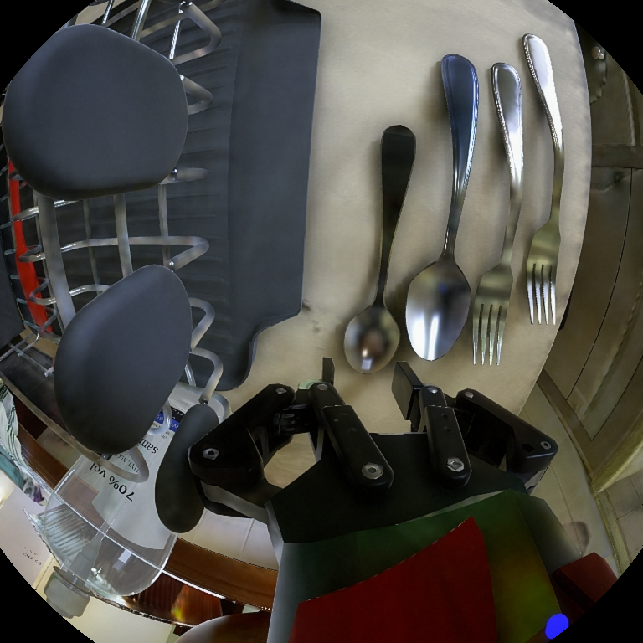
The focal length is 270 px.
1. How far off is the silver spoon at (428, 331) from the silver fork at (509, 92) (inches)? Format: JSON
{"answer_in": 6.3}
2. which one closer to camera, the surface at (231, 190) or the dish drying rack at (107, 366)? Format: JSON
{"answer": "dish drying rack at (107, 366)"}
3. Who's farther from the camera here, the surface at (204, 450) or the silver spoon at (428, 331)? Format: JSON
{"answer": "silver spoon at (428, 331)"}
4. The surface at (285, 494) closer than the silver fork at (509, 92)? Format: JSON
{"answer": true}
